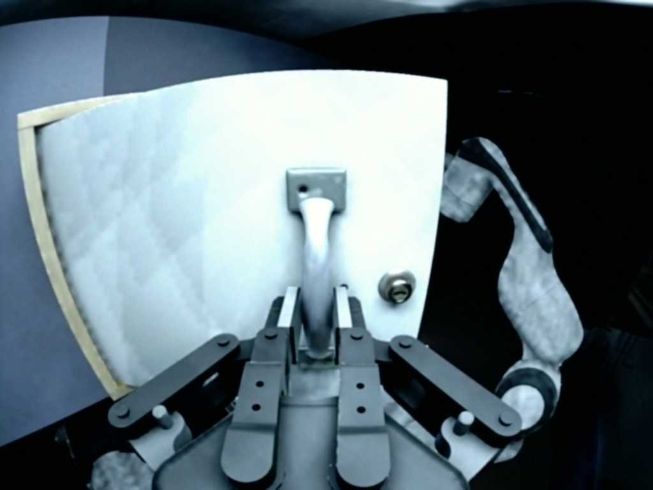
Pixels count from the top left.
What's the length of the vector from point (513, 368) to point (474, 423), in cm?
40.8 cm.
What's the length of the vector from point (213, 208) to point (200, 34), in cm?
41.2 cm.
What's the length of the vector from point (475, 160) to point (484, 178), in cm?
3.6 cm.
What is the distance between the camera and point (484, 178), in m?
0.434 m.
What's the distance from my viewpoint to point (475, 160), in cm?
43.0 cm.
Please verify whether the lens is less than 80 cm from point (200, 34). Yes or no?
Yes.
